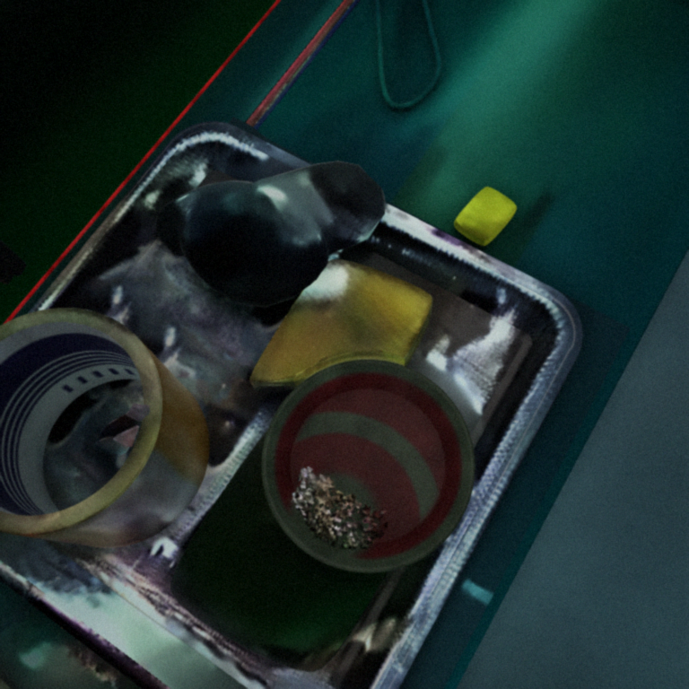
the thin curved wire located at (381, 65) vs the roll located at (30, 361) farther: The thin curved wire.
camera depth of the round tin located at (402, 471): 12.2 in.
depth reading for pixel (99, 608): 11.5 in.
